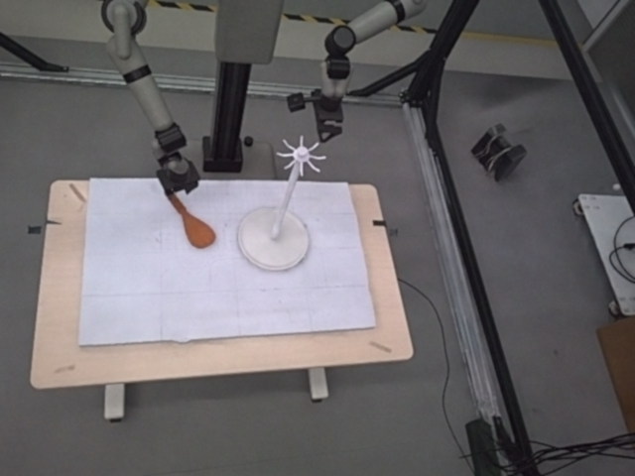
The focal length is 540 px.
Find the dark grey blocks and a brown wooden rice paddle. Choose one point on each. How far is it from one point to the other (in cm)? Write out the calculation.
Dark grey blocks: at (508, 156), depth ≈ 268.3 cm
Brown wooden rice paddle: at (197, 230), depth ≈ 153.9 cm
Offset in the image plane ≈ 135.3 cm
Depth offset = 268.3 - 153.9 = 114.4 cm
Straight-line distance = √(offset in the image plane² + depth offset²) = √(135.3² + 114.4²) = 177.2 cm
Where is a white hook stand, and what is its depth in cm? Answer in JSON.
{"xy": [267, 236], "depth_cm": 157.8}
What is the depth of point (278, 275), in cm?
153.7
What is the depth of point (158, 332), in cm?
137.8
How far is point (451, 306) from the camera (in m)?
2.36
